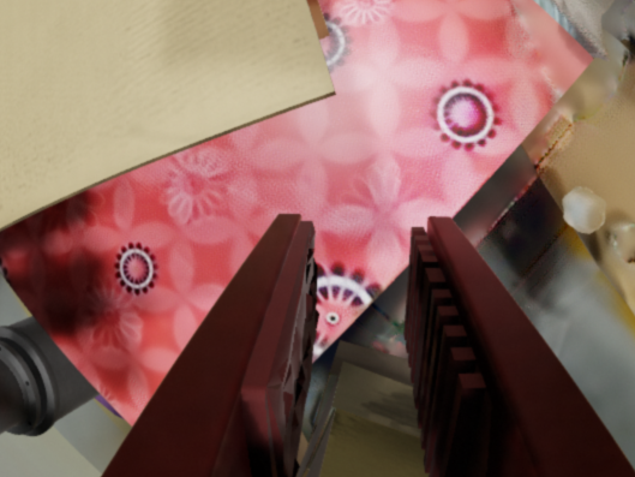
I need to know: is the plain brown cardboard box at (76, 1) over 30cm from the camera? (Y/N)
N
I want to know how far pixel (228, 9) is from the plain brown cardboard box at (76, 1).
7cm
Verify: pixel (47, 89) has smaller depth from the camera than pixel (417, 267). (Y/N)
N
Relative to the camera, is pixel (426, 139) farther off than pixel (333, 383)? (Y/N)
N
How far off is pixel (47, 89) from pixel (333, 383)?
88cm
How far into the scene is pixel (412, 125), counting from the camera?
39cm
